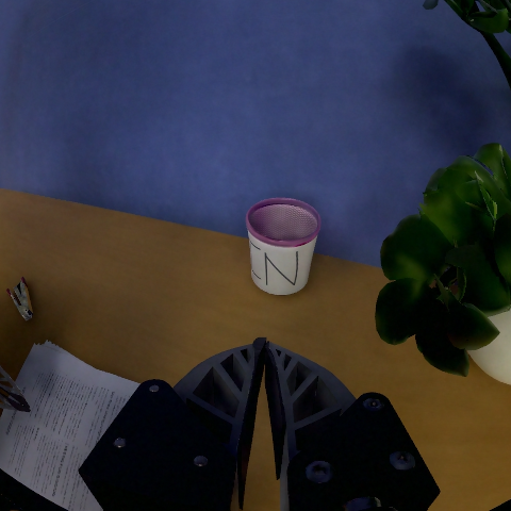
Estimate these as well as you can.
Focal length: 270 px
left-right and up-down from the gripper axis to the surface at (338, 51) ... right by 0.075 m / up by 0.245 m
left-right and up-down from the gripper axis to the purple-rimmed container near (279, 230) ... right by 0.014 m / up by 0.039 m
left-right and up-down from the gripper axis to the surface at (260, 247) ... left by 0.010 m / up by 0.025 m
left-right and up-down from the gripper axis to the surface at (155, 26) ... left by 0.151 m / up by 0.327 m
